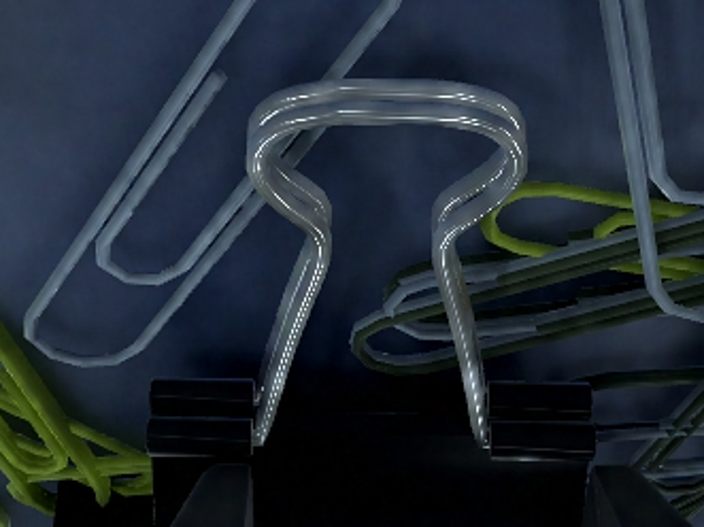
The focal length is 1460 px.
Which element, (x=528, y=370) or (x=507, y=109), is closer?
(x=507, y=109)

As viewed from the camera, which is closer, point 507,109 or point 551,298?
point 507,109

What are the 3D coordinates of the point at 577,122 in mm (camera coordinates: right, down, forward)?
(14, -9, 88)

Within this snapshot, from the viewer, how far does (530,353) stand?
11.0 centimetres

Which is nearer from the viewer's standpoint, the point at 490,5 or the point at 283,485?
the point at 490,5

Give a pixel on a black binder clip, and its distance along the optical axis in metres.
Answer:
(468,506), 0.108 metres

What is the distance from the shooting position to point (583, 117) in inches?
3.47

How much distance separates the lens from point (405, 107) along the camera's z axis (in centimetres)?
7.9

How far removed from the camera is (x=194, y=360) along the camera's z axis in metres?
0.111

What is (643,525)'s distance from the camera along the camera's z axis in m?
0.094

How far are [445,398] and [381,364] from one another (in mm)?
10

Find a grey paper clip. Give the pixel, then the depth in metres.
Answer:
(609, 11), 0.077 metres

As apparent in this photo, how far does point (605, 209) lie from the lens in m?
0.095

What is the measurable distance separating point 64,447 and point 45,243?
2.4 cm

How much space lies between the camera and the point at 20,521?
13.4 centimetres

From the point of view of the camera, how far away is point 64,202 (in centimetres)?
9.5

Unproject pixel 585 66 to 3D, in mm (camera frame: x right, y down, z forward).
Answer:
(13, -11, 84)

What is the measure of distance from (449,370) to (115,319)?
26 mm
